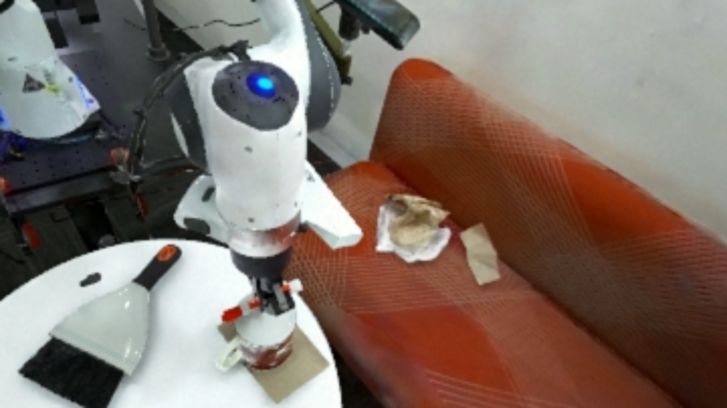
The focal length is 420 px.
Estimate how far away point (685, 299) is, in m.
0.886
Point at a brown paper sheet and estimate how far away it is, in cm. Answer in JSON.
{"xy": [307, 360], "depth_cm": 67.1}
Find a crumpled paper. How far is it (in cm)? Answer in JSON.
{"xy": [417, 233], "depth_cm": 118.9}
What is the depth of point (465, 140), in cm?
113.9
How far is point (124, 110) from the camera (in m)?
0.971
